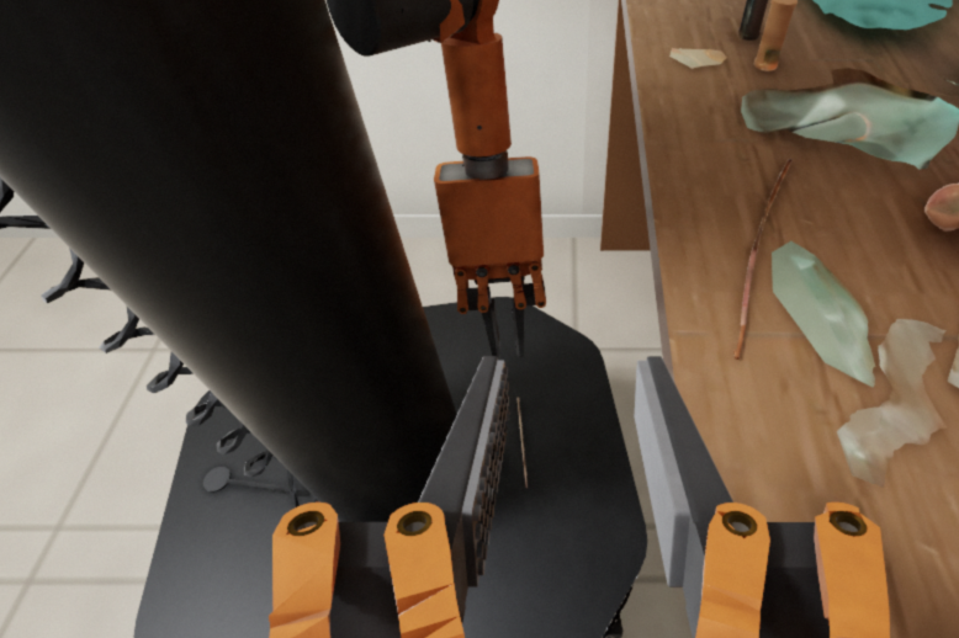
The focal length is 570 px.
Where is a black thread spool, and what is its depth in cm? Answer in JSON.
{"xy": [750, 25], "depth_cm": 53.3}
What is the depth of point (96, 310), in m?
1.27
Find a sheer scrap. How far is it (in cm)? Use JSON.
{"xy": [864, 458], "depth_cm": 28.0}
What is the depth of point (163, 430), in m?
1.09
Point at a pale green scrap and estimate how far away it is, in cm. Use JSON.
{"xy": [836, 334], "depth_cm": 32.1}
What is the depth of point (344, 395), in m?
0.37
